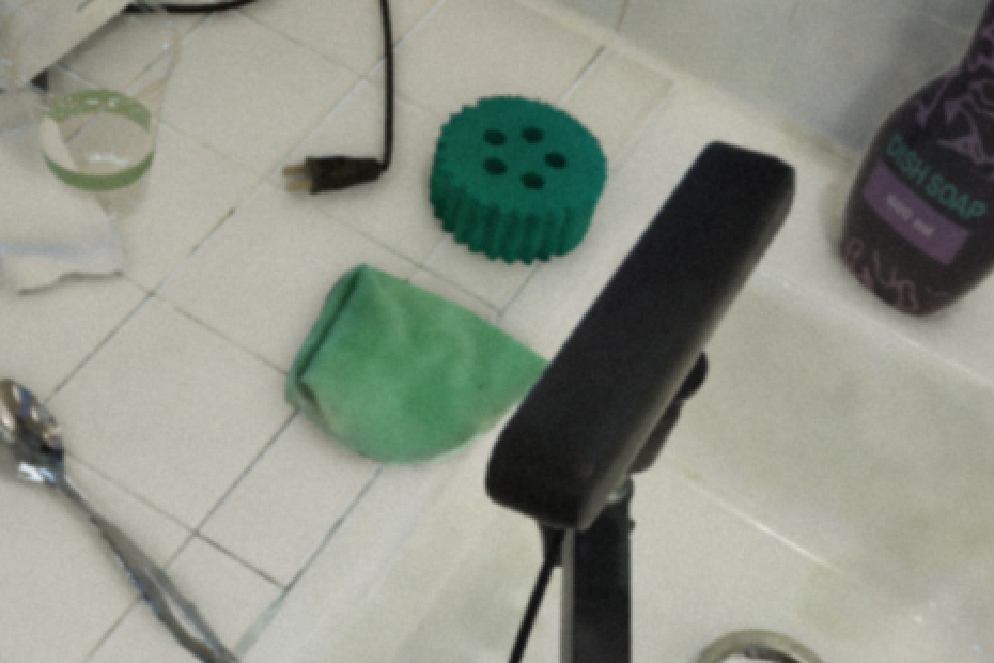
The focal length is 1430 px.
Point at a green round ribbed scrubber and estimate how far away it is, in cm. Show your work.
Location: (511, 208)
Opposite edges: (436, 148), (594, 210)
Span in pixels = sqrt((594 - 436)**2 + (210 - 148)**2) = 170 px
Physical span ~ 9.9 cm
Distance from the camera = focal length * physical span / span in pixels = 1430 * 9.9 / 170 = 83.3 cm
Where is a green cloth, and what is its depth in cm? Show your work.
Location: (377, 364)
Opposite edges: (310, 331), (495, 423)
Span in pixels = sqrt((495 - 310)**2 + (423 - 331)**2) = 207 px
Physical span ~ 11.3 cm
Distance from the camera = focal length * physical span / span in pixels = 1430 * 11.3 / 207 = 78.1 cm
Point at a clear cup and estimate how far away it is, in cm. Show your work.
Location: (84, 52)
Opposite edges: (11, 76), (159, 113)
Span in pixels = sqrt((159 - 11)**2 + (113 - 76)**2) = 153 px
Physical span ~ 8.0 cm
Distance from the camera = focal length * physical span / span in pixels = 1430 * 8.0 / 153 = 74.8 cm
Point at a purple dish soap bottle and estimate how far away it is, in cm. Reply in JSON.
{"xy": [930, 236], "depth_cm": 80.0}
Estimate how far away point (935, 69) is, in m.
0.849
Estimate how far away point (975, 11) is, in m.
0.810
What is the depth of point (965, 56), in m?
0.742
